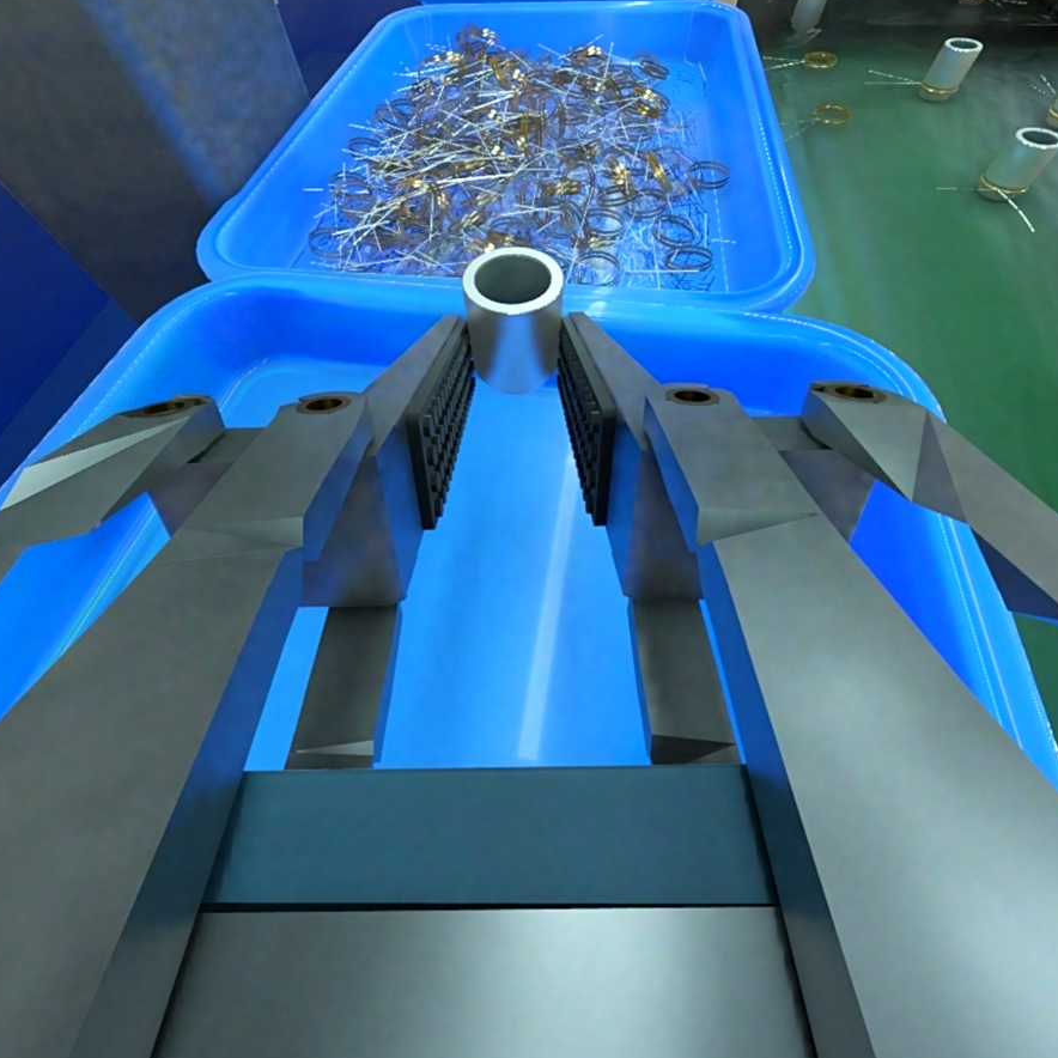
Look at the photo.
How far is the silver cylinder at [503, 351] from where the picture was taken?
115 millimeters
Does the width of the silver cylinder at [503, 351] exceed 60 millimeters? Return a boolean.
false
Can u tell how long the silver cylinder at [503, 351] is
37 millimeters
